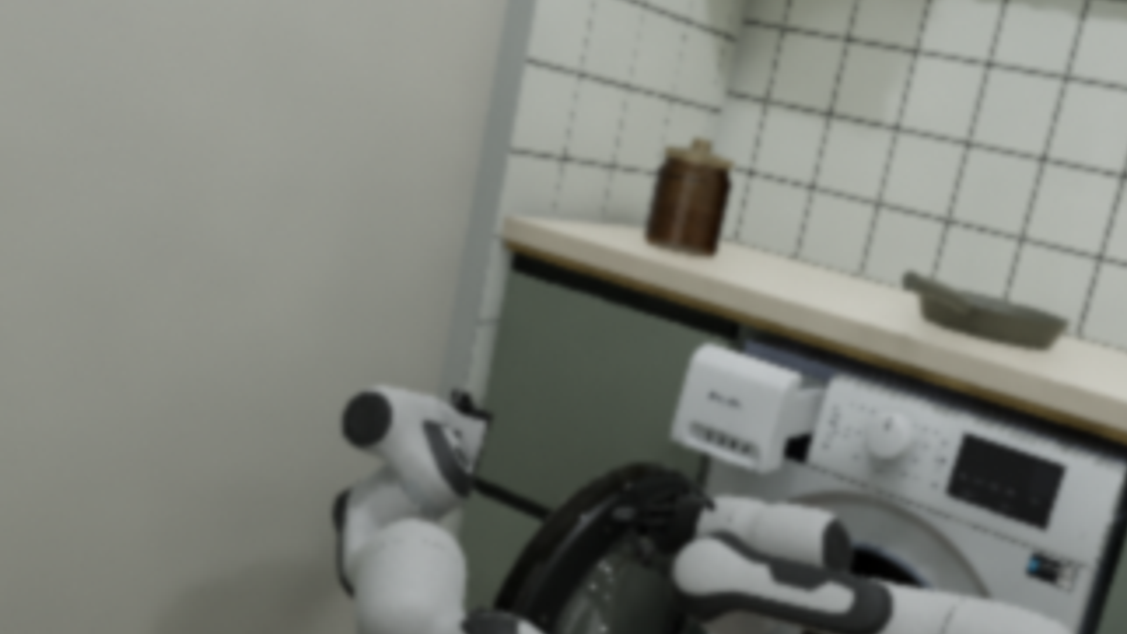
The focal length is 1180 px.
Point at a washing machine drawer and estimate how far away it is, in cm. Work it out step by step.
Position in the image: (729, 425)
Edge pixels: (682, 390), (811, 433)
Size in pixels = √((811 − 682)² + (433 − 390)²) = 136 px
Actual size ≈ 20.3 cm
Depth = focal length × actual size / size in pixels = 1180 × 20.3 / 136 = 176.1 cm
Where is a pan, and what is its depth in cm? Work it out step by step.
Position in the image: (1027, 331)
Edge pixels: (917, 296), (1059, 339)
Size in pixels = √((1059 − 917)² + (339 − 296)²) = 148 px
Actual size ≈ 22.8 cm
Depth = focal length × actual size / size in pixels = 1180 × 22.8 / 148 = 181.8 cm
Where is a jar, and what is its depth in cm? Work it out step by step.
Position in the image: (691, 204)
Edge pixels: (654, 188), (727, 202)
Size in pixels = √((727 − 654)² + (202 − 188)²) = 74 px
Actual size ≈ 12.8 cm
Depth = focal length × actual size / size in pixels = 1180 × 12.8 / 74 = 204.1 cm
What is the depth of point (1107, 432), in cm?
153.8
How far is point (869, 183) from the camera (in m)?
2.324
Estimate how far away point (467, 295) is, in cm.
201.5
